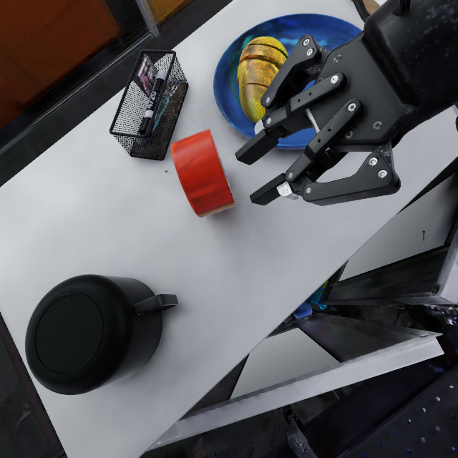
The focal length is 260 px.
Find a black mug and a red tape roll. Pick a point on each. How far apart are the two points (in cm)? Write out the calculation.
Black mug: at (94, 321), depth ≈ 25.4 cm
Red tape roll: at (205, 174), depth ≈ 27.5 cm
Offset in the image plane ≈ 18.6 cm
Depth offset = 27.5 - 25.4 = 2.1 cm
Straight-line distance = √(offset in the image plane² + depth offset²) = √(18.6² + 2.1²) = 18.7 cm
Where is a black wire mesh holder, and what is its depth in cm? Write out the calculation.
Position in the image: (111, 127)
Edges: (132, 157), (169, 50)
Span in pixels = √((169 - 132)² + (157 - 50)²) = 113 px
Actual span ≈ 16.7 cm
Depth = focal length · actual span / span in pixels = 260 · 16.7 / 113 = 38.4 cm
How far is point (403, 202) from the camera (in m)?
0.325
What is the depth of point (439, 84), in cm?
13.6
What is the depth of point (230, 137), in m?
0.393
